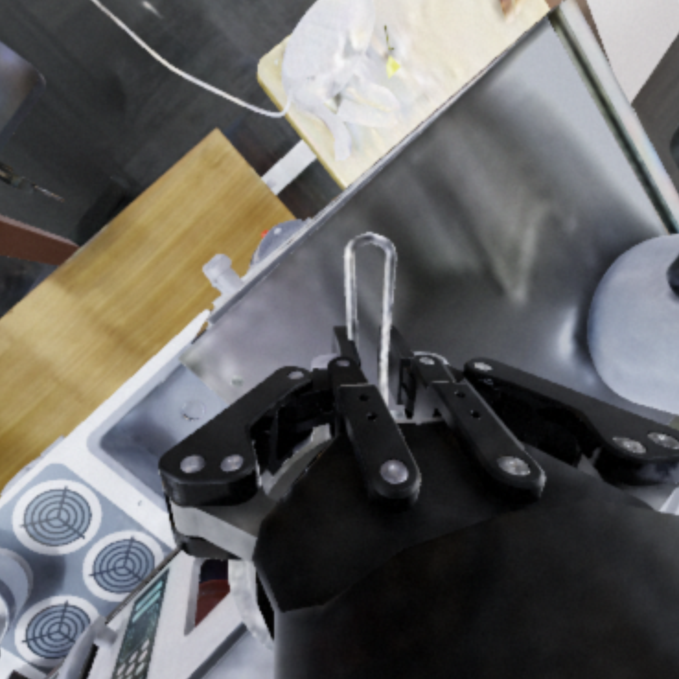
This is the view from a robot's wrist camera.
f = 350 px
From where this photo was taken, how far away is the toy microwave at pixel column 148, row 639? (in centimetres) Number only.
27.1
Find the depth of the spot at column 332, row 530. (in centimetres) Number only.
6.8
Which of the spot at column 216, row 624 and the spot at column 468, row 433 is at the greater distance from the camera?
spot at column 216, row 624
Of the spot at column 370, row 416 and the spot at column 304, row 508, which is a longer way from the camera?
spot at column 370, row 416
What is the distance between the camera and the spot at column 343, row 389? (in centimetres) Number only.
10.4
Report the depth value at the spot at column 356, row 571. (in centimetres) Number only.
6.1
